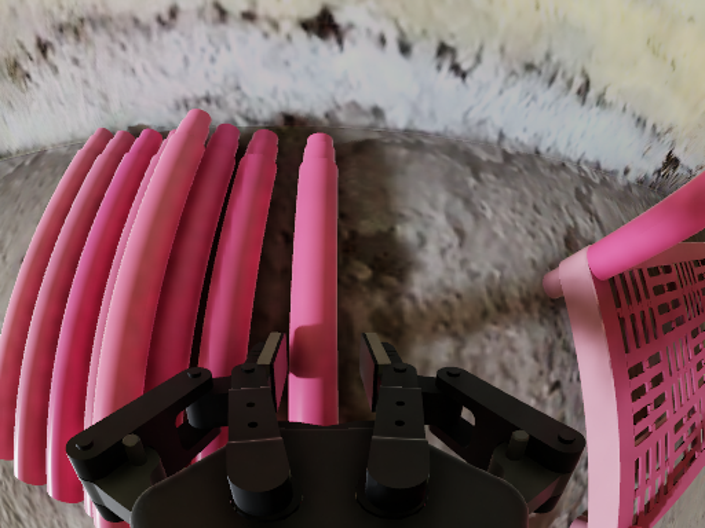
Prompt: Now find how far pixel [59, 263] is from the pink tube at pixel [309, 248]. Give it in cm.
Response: About 15.6 cm.

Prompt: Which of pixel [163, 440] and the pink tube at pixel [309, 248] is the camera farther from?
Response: The pink tube at pixel [309, 248].

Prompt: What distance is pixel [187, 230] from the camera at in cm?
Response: About 16.0 cm.

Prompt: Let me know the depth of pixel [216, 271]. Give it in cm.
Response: About 15.7 cm.

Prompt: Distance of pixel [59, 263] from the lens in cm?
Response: About 13.8 cm.

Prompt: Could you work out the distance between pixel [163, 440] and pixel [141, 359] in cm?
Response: About 7.0 cm.

